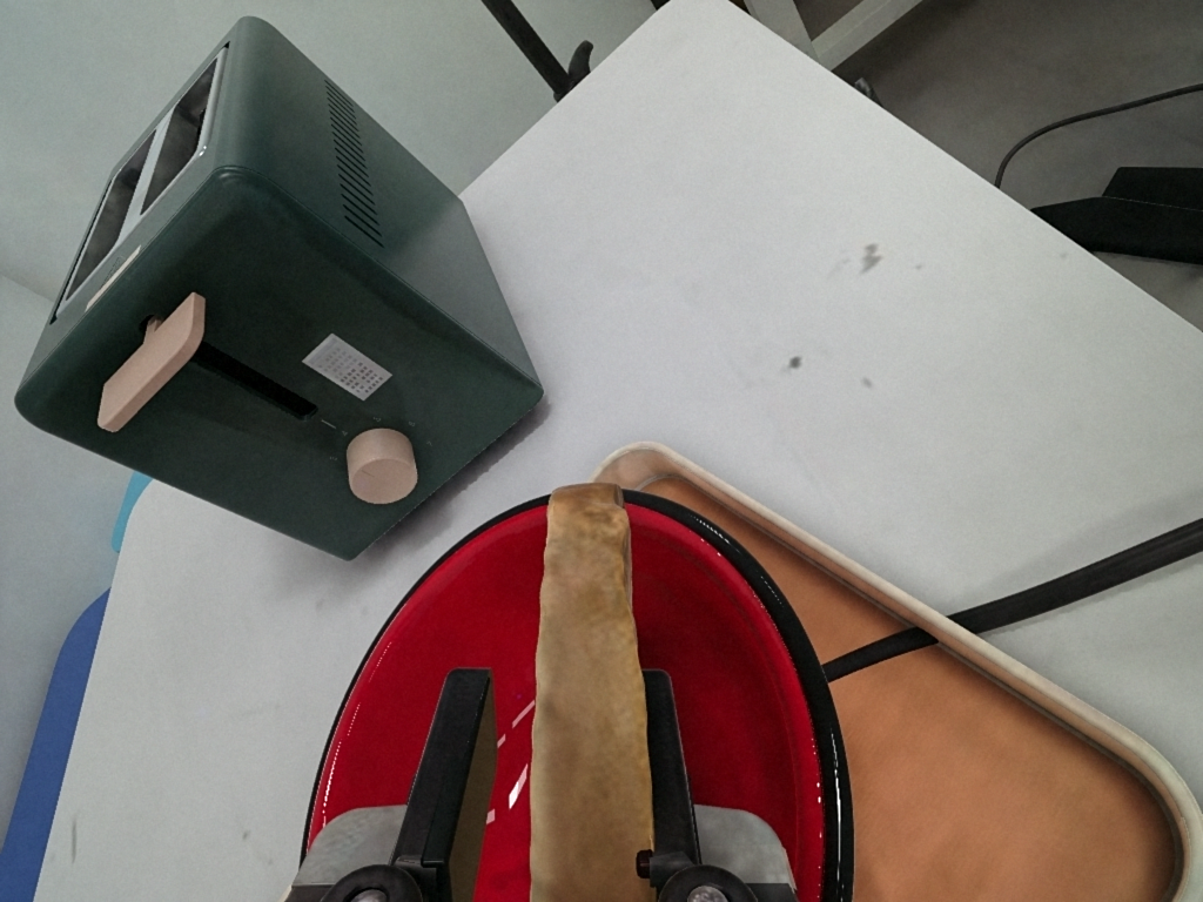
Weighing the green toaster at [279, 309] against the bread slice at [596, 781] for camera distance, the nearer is the bread slice.
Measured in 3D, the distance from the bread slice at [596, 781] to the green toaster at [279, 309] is 22 cm.
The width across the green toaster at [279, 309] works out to 23 cm.
